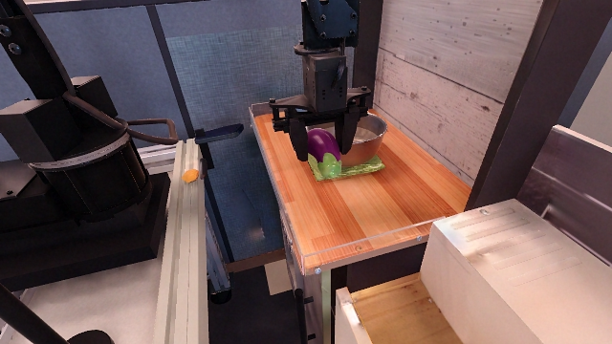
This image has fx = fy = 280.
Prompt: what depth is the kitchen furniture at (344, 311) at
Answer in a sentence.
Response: It's about 13.1 inches away.

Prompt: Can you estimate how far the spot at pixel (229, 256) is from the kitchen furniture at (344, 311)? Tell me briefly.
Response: Somewhere around 24.4 inches.

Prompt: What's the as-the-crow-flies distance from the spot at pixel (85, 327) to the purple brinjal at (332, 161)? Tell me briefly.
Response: approx 12.4 inches

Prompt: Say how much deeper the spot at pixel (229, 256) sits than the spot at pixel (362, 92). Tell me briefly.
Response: 23.5 inches farther.

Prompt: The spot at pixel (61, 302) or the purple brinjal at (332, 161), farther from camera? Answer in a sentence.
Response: The spot at pixel (61, 302) is further.

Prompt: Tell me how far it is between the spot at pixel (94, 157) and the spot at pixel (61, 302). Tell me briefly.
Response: About 7.3 inches apart.

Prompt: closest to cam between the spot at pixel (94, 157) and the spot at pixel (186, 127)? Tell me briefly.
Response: Should be the spot at pixel (94, 157).

